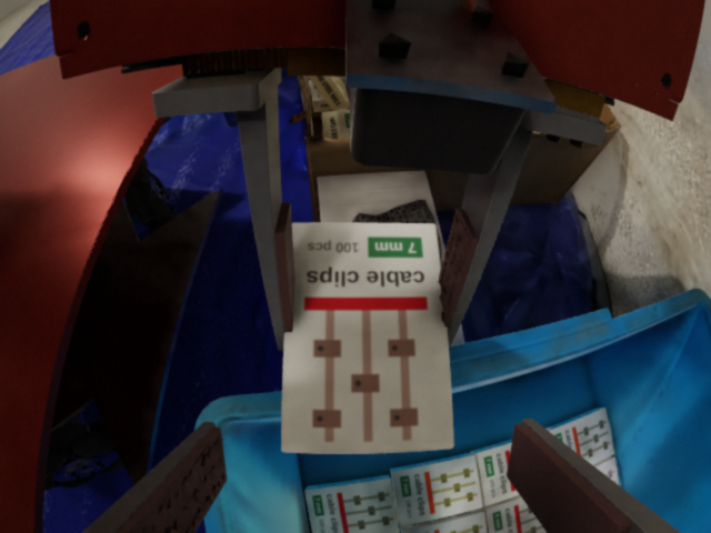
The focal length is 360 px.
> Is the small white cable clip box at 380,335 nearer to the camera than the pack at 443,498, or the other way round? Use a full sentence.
In the comparison between the pack at 443,498 and the small white cable clip box at 380,335, the closer to the camera is the small white cable clip box.
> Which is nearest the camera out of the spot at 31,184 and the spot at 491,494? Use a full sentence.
Between the spot at 31,184 and the spot at 491,494, the one more in the foreground is the spot at 31,184.
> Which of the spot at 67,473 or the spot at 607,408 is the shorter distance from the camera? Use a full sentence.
Of the spot at 607,408 and the spot at 67,473, the one nearer the lens is the spot at 67,473.
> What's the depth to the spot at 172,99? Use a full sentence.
Measured from the camera, the spot at 172,99 is 67 millimetres away.
